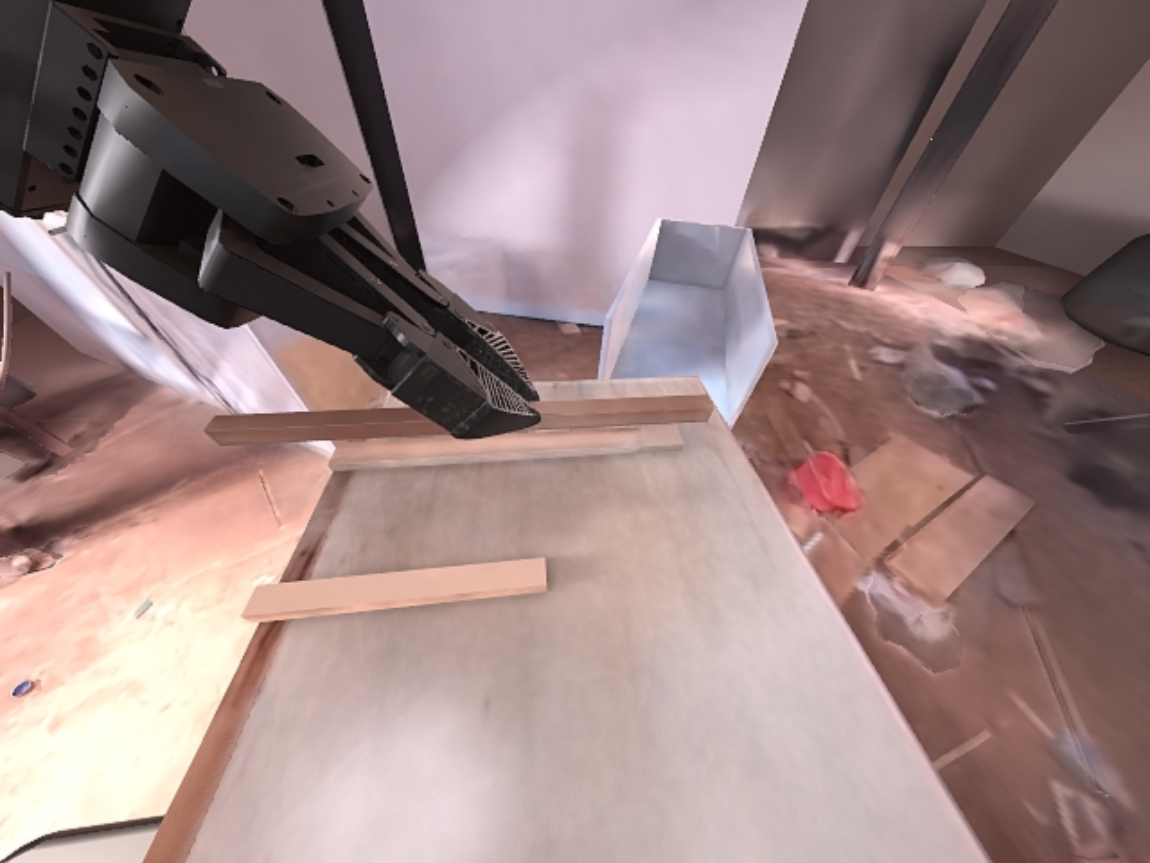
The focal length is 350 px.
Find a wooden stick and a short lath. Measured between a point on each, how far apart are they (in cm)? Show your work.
Wooden stick: pixel (556, 450), depth ≈ 32.3 cm
Short lath: pixel (521, 570), depth ≈ 24.0 cm
Difference across the image ≈ 8.1 cm
Depth difference = 32.3 − 24.0 = 8.3 cm
Total distance = √(difference across the image² + depth difference²) = √(8.1² + 8.3²) = 11.6 cm
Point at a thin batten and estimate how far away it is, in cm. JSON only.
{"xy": [286, 423], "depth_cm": 19.6}
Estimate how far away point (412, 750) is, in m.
0.182
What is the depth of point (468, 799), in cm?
17.1
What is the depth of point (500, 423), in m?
0.178
